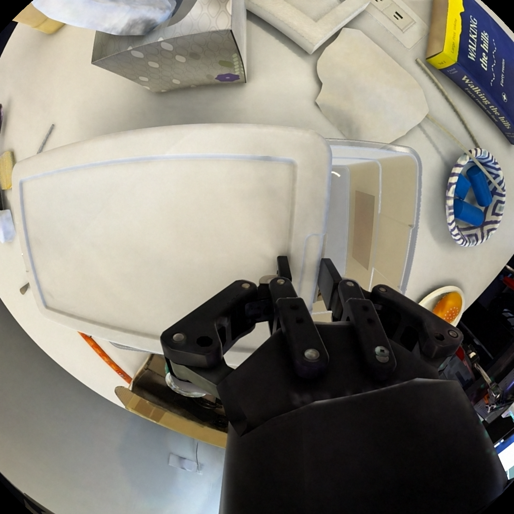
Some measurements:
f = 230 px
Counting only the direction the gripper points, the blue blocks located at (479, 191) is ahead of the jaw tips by one hundred six millimetres.
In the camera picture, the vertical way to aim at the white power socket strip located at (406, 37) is up.
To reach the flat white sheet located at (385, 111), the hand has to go right.
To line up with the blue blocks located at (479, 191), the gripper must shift right.
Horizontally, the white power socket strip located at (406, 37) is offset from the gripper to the right.
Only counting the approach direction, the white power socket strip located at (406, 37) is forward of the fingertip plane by one hundred twenty-seven millimetres.
